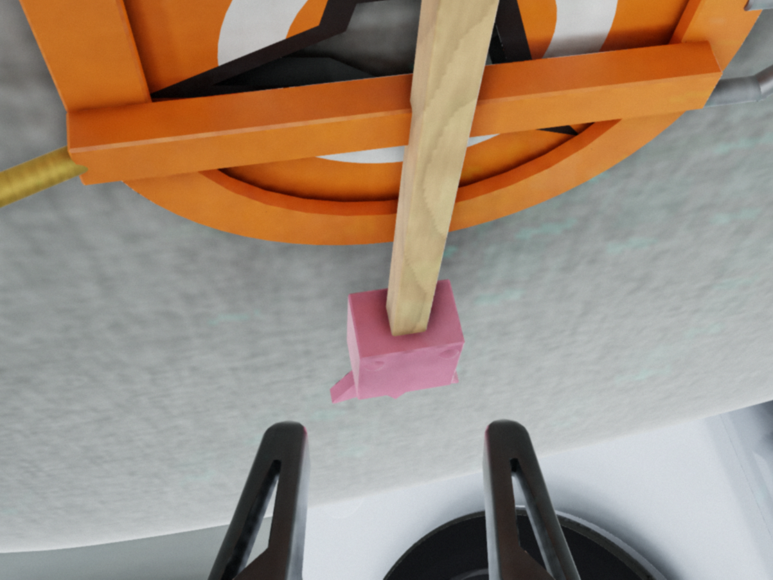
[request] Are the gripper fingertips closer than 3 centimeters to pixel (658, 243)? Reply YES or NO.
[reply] NO
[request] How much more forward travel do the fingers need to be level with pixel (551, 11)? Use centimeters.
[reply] 0.8 centimeters
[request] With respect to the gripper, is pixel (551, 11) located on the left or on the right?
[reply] right
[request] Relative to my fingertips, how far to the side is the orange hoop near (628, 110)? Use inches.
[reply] 1.0 inches right
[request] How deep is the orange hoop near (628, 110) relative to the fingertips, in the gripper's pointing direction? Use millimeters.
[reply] 5 millimeters
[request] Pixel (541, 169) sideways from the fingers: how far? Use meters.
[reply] 0.017 meters right
